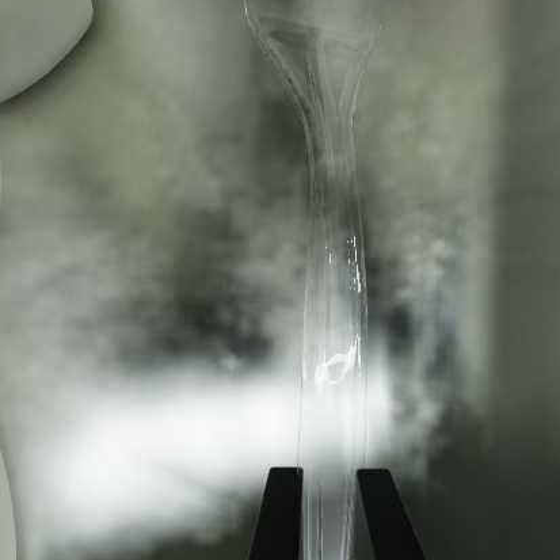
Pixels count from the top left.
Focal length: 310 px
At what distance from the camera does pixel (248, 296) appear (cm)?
9.9 cm from the camera.

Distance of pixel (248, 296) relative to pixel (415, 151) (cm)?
My estimate is 6.5 cm.

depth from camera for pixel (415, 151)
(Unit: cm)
Close to 9.3 cm.

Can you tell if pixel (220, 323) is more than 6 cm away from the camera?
yes

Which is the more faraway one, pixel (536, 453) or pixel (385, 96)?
Pixel (385, 96) sits farther back.

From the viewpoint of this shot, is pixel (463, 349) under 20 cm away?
yes

